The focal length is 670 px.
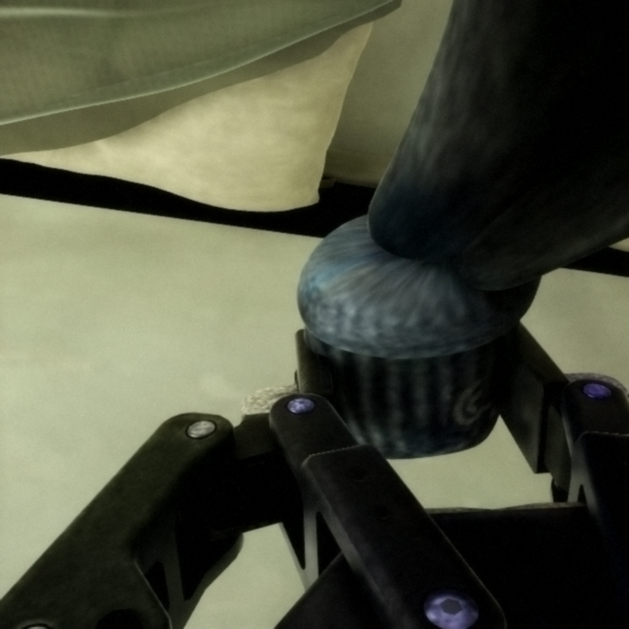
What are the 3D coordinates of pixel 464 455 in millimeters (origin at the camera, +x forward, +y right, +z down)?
(327, 73, 69)

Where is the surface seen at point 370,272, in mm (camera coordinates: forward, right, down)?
(134, 11, -8)

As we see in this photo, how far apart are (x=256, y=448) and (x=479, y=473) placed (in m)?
0.23

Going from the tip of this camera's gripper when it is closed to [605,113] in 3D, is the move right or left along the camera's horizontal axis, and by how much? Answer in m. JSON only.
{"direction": "right", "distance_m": 0.023}

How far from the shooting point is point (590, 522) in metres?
0.10

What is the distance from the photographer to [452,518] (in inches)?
3.90

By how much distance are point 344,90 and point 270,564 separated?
21.2 cm

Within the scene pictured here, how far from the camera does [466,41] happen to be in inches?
4.24

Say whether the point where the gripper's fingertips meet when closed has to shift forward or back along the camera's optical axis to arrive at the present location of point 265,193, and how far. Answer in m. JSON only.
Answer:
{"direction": "forward", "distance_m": 0.148}

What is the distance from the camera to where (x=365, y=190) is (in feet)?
1.31

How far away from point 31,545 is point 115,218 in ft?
0.52

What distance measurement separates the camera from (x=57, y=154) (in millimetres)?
301

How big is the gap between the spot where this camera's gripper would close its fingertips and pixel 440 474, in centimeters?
16.2

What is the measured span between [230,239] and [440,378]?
215mm

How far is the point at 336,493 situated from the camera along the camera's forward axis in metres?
0.09

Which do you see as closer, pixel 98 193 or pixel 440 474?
pixel 440 474

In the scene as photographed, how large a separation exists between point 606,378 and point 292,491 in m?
0.07

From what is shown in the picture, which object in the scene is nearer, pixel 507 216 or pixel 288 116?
pixel 507 216

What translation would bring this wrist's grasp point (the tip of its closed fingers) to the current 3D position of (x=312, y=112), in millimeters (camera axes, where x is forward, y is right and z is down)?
(125, -25, -101)

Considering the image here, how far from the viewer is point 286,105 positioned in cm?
29.1

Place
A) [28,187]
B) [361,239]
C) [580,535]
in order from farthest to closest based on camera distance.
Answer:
[28,187], [361,239], [580,535]

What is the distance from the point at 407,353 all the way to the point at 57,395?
197 mm

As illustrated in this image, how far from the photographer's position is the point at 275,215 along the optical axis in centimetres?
38.1

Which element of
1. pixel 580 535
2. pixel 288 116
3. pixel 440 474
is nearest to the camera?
pixel 580 535

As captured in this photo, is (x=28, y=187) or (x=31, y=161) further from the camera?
(x=28, y=187)

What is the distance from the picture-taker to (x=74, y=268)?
317 mm

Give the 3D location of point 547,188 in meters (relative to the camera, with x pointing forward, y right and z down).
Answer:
(0.115, 0.040, -0.022)
